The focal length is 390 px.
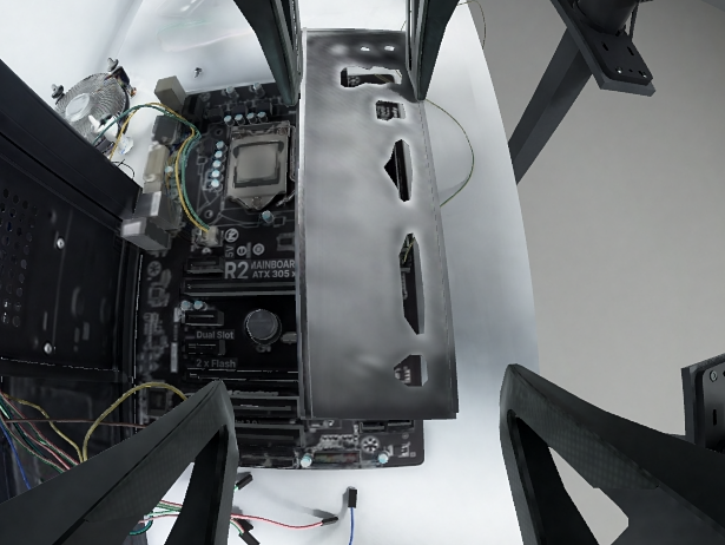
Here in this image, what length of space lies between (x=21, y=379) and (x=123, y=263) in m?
0.16

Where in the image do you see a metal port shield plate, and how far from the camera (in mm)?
(347, 250), 128 mm

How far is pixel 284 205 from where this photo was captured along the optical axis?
27.5cm

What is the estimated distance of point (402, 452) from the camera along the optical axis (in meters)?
0.23

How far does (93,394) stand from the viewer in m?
0.24

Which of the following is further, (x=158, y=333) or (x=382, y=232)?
(x=158, y=333)

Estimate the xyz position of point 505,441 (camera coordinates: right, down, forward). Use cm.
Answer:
(3.8, 4.4, 9.0)

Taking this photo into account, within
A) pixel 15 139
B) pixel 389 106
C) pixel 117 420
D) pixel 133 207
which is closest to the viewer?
pixel 15 139

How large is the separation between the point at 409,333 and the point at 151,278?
0.740ft

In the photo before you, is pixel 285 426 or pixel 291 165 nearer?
pixel 285 426

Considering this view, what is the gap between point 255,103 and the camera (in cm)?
30.0

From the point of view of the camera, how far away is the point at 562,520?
70 mm

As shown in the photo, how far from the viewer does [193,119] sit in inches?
11.56

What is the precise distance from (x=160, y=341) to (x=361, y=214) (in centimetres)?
20.1

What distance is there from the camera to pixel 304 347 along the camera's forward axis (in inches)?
4.51

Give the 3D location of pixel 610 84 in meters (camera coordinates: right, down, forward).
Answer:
(0.263, -0.198, 0.317)

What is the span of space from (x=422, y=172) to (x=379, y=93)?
4.2 cm

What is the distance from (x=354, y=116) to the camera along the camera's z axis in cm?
14.4
